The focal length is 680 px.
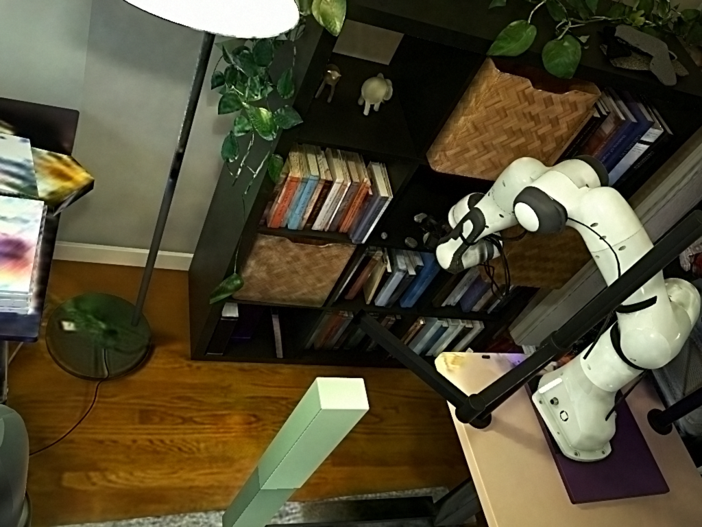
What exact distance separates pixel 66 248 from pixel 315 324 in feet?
3.030

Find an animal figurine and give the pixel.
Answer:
(329, 72)

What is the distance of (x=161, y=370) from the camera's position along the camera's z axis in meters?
2.330

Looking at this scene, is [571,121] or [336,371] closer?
[571,121]

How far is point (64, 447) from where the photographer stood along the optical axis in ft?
6.757

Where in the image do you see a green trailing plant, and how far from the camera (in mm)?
(243, 77), 1646 mm

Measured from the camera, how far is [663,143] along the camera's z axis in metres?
1.891

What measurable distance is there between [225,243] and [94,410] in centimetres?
69.7

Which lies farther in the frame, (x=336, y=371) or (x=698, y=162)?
(x=336, y=371)

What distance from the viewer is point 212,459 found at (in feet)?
7.247

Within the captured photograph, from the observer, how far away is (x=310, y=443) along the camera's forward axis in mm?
1526

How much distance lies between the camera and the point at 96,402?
2.179 metres

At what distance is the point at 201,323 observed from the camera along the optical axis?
228.3cm

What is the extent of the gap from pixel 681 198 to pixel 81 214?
2.064 metres

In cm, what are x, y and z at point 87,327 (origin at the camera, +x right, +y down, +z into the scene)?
(-89.4, 21.7, 229.1)

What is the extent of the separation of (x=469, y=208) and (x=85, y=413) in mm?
1369

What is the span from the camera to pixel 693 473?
64.31 inches

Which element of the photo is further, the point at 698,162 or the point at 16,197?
the point at 698,162

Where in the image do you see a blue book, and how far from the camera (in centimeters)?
[646,120], 181.6 centimeters

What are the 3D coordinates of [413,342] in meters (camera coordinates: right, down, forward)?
(0.248, 0.317, 2.703)
